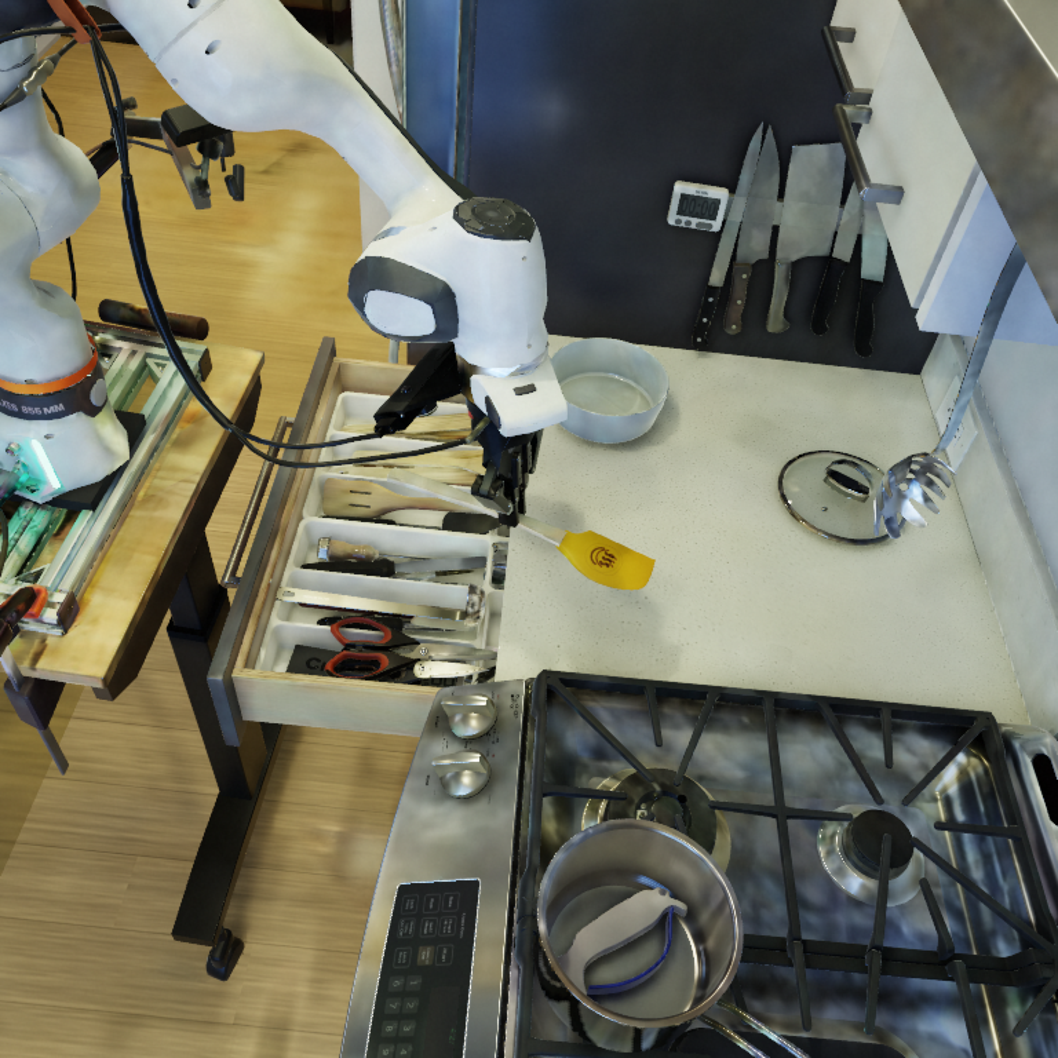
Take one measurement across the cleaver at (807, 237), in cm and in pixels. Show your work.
Physical size ≈ 7.8 cm
Edges: (778, 233), (831, 241)
Apparent size = sqrt((831 - 778)^2 + (241 - 233)^2) = 54 px
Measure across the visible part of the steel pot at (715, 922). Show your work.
Physical size ≈ 17.3 cm
Edges: (553, 1009), (742, 922)
Apparent size = sqrt((742 - 553)^2 + (1009 - 922)^2) = 208 px
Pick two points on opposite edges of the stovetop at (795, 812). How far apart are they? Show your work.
Physical size ≈ 27.6 cm
Edges: (783, 951), (807, 694)
Apparent size = sqrt((807 - 783)^2 + (951 - 694)^2) = 258 px
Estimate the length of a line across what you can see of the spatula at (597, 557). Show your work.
Physical size ≈ 15.3 cm
Edges: (519, 522), (647, 581)
Apparent size = sqrt((647 - 519)^2 + (581 - 522)^2) = 141 px
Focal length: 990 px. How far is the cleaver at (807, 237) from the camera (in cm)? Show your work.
Depth = focal length * physical size / apparent size = 990 * 7.8 / 54 = 143.0 cm
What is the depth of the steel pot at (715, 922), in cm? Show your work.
Depth = focal length * physical size / apparent size = 990 * 17.3 / 208 = 82.3 cm
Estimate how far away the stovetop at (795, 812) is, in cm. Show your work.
Depth = focal length * physical size / apparent size = 990 * 27.6 / 258 = 105.9 cm
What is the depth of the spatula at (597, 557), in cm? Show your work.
Depth = focal length * physical size / apparent size = 990 * 15.3 / 141 = 107.4 cm
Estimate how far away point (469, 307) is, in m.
0.859
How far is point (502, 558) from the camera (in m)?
1.400
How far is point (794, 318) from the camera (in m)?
1.526
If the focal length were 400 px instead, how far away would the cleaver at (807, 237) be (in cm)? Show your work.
Depth = focal length * physical size / apparent size = 400 * 7.8 / 54 = 57.8 cm
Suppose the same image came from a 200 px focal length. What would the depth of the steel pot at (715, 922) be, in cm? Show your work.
Depth = focal length * physical size / apparent size = 200 * 17.3 / 208 = 16.6 cm
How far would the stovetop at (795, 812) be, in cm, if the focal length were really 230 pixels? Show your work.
Depth = focal length * physical size / apparent size = 230 * 27.6 / 258 = 24.6 cm
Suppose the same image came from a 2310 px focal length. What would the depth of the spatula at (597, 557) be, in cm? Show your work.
Depth = focal length * physical size / apparent size = 2310 * 15.3 / 141 = 250.7 cm
